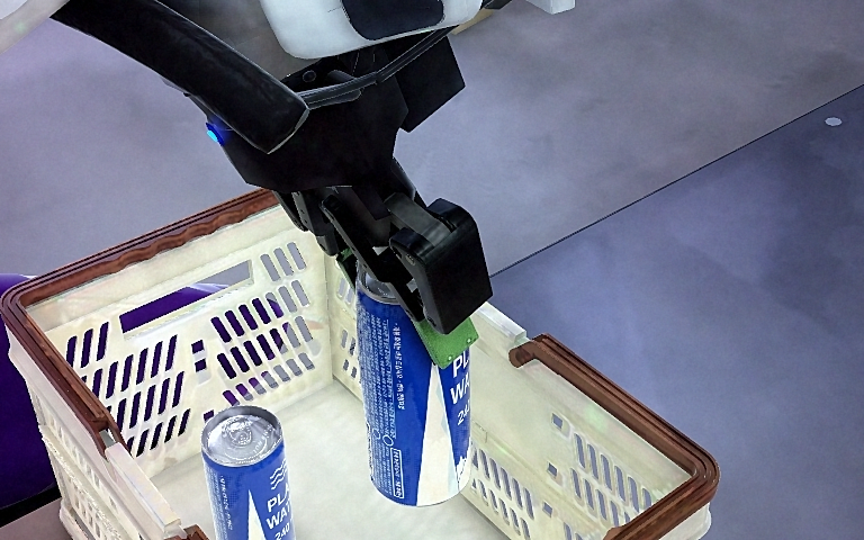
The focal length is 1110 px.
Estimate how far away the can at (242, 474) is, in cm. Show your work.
Physical size ~ 5.2 cm
Edges: (206, 479), (287, 470)
Size in the image = sqrt((287 - 206)**2 + (479 - 470)**2) = 81 px
Distance = focal length * physical size / size in the image = 1110 * 5.2 / 81 = 71.3 cm
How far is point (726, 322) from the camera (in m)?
2.36
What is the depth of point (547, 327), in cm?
234.9
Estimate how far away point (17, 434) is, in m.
1.29
